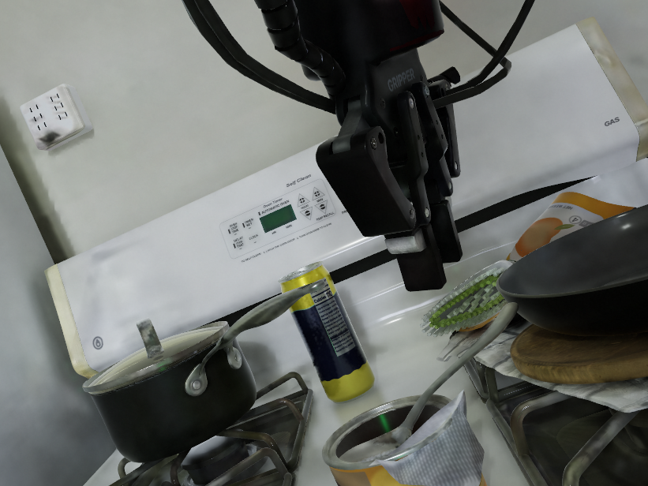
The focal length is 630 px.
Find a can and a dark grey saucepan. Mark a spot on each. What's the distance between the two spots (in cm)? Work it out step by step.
Can: at (329, 319), depth ~ 66.7 cm
Dark grey saucepan: at (144, 412), depth ~ 60.5 cm
Offset in the image plane ~ 20.2 cm
Depth offset = 66.7 - 60.5 = 6.2 cm
Distance = sqrt(offset in the image plane**2 + depth offset**2) = sqrt(20.2**2 + 6.2**2) = 21.1 cm
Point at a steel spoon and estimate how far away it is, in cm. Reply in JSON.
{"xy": [389, 439], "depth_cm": 39.3}
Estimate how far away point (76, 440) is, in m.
0.842
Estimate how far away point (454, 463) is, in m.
0.341
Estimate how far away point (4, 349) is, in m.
0.779
